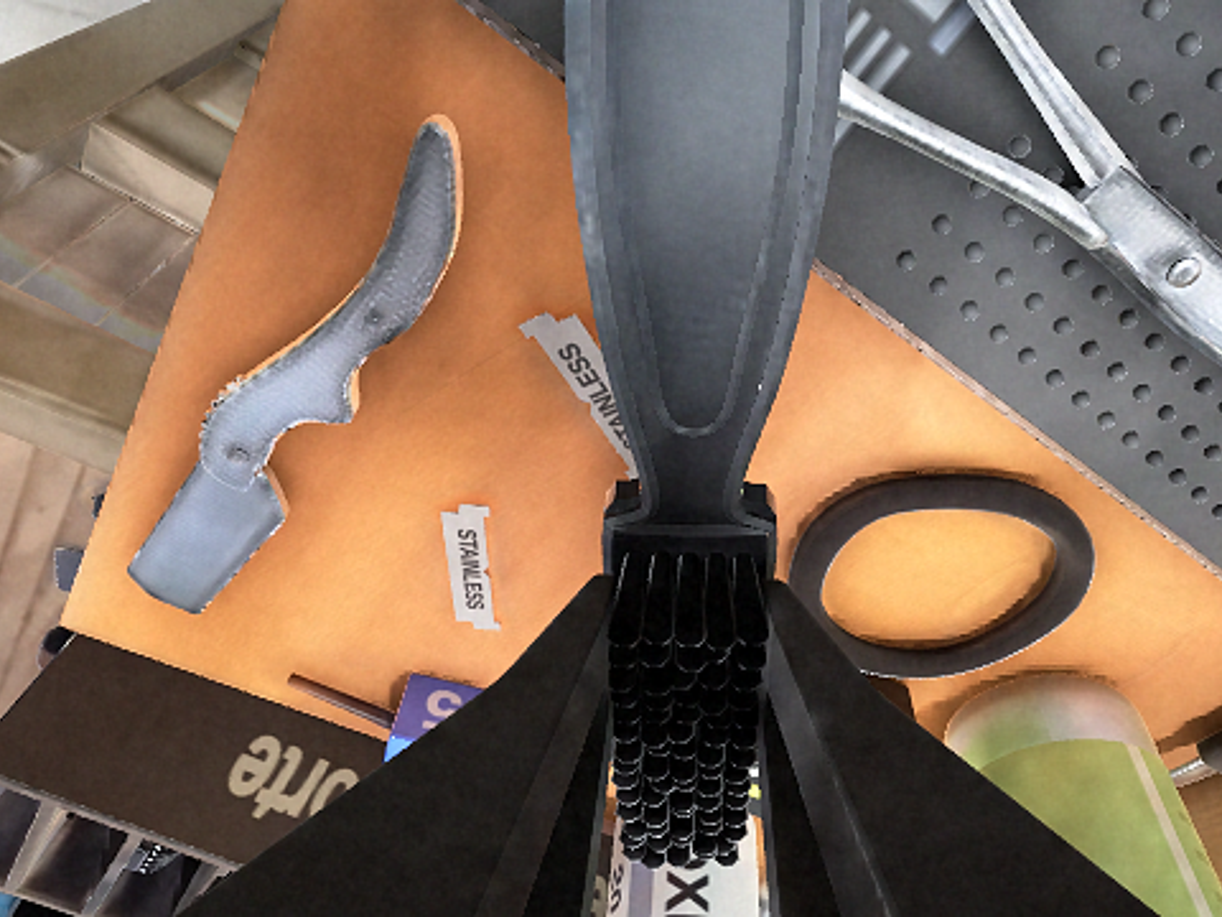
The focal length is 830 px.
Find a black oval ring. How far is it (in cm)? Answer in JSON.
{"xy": [1055, 604], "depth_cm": 19.4}
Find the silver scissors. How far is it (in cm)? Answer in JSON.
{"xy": [1131, 222], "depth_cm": 13.0}
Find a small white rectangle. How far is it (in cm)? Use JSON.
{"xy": [474, 604], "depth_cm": 20.6}
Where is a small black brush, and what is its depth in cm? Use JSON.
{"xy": [686, 289], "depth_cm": 8.4}
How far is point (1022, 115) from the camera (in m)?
0.128
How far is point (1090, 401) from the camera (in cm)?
16.2
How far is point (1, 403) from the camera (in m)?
0.492
